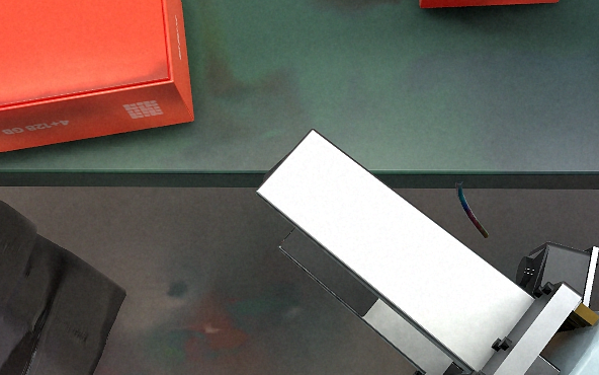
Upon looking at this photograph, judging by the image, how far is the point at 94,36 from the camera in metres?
0.363

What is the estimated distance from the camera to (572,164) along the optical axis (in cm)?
38.3

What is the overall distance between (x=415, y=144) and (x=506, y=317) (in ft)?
0.695

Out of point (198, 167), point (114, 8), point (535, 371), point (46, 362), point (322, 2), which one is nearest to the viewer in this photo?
point (535, 371)

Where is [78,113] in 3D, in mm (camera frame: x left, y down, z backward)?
(130, -44, -369)

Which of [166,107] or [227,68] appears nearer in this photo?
[166,107]

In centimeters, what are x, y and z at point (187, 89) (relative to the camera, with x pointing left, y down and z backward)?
(7.0, -6.1, -39.6)

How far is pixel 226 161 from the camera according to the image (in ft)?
1.296

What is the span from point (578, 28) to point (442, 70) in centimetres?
9.2

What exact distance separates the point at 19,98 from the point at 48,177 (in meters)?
0.071

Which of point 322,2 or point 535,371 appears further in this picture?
point 322,2

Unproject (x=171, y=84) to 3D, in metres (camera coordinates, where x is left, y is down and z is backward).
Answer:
(0.072, -0.058, -0.354)

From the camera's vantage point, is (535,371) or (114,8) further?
(114,8)

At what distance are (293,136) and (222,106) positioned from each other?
0.051 metres

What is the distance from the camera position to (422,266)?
0.198m

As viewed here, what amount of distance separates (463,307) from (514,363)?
27mm

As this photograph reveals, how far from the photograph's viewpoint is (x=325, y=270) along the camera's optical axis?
0.297 metres

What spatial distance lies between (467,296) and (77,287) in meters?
0.780

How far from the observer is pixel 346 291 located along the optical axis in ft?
0.965

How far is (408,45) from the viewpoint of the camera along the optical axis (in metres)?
0.412

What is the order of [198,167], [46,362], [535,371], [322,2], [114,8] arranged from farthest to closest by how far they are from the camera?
[46,362]
[322,2]
[198,167]
[114,8]
[535,371]

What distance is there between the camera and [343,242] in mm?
202

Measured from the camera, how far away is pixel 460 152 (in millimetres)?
389
